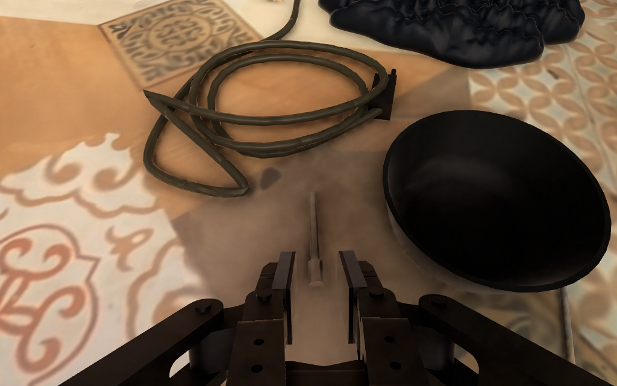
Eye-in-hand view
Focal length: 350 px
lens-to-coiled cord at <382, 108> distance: 239 millimeters
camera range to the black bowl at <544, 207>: 188 millimeters
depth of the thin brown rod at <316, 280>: 177 millimeters
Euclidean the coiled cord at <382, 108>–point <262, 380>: 203 millimeters
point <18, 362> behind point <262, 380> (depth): 94 millimeters
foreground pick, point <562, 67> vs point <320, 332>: Point <320, 332>
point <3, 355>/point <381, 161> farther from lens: Point <381, 161>
